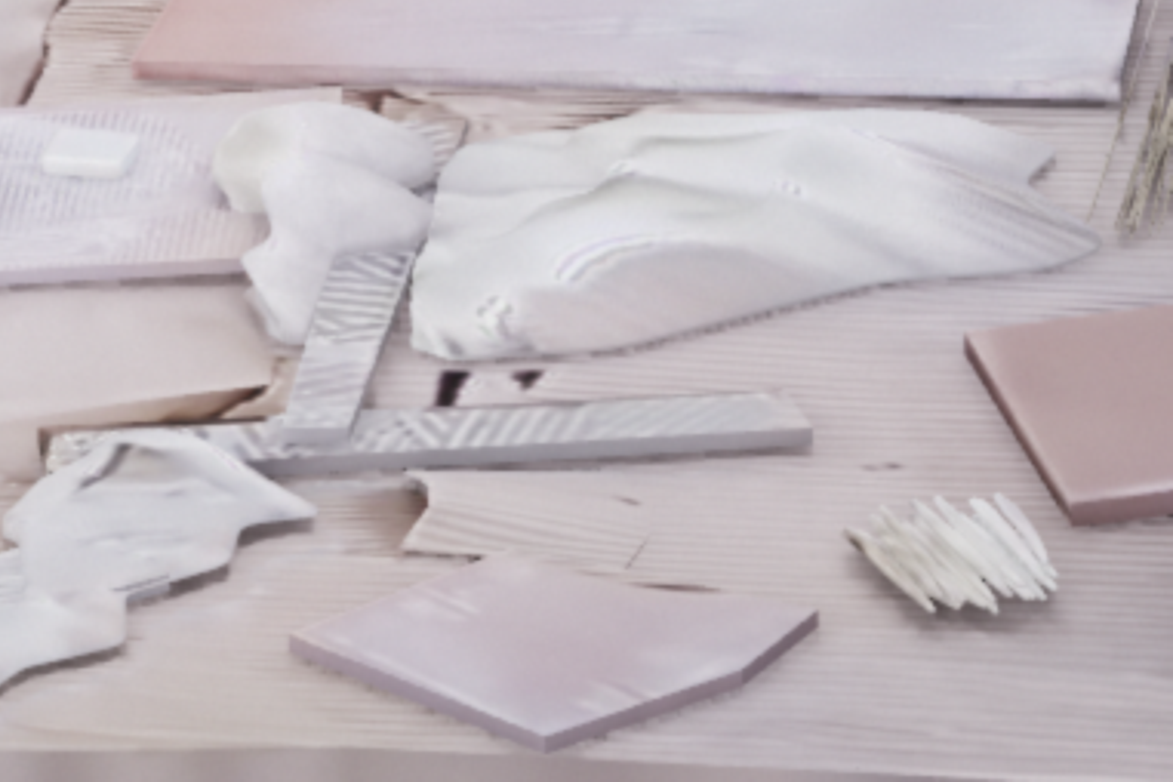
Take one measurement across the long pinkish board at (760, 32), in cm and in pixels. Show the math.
Actual size ~ 45.3 cm
Endpoints: (157, 19), (1132, 41)
Size in the image = sqrt((1132 - 157)**2 + (41 - 19)**2) = 975 px
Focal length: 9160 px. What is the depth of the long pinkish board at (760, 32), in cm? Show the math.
Depth = focal length * actual size / size in the image = 9160 * 45.3 / 975 = 425.6 cm
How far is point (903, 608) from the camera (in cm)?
369.9
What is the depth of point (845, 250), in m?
3.945
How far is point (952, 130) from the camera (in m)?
4.020
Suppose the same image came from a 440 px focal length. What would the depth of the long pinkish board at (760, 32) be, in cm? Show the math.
Depth = focal length * actual size / size in the image = 440 * 45.3 / 975 = 20.4 cm
